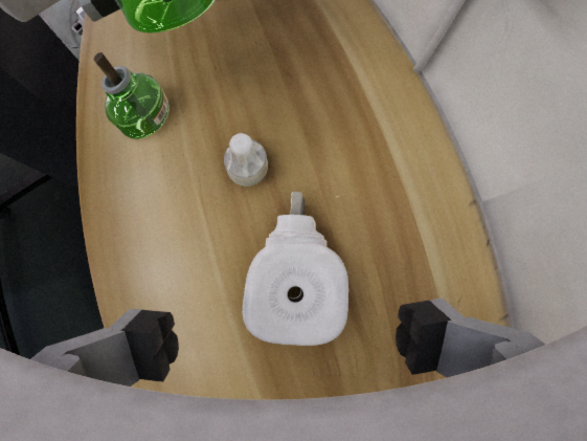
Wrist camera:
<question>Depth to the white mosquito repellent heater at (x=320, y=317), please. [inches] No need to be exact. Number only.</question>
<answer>6</answer>
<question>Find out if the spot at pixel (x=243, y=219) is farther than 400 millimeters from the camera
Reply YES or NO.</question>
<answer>NO</answer>
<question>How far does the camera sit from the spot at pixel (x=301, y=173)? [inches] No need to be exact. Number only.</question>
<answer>8</answer>
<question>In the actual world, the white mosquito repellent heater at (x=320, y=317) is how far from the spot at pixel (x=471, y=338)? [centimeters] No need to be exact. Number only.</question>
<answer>9</answer>
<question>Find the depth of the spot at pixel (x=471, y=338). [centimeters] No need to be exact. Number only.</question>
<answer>6</answer>
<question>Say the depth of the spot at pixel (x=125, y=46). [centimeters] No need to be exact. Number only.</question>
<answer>21</answer>
